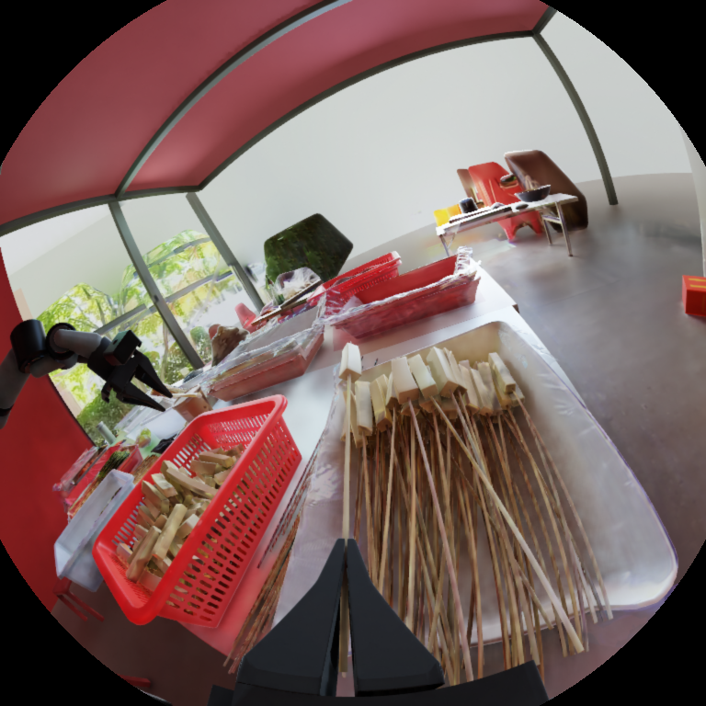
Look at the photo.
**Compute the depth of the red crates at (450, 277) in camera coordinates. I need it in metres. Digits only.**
0.567

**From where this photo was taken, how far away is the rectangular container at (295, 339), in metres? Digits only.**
0.640

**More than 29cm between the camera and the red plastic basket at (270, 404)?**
Yep.

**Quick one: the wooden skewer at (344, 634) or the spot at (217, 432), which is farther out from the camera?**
spot at (217, 432)

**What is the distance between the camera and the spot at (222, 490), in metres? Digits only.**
0.236

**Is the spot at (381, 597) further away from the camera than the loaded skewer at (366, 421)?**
Nope.

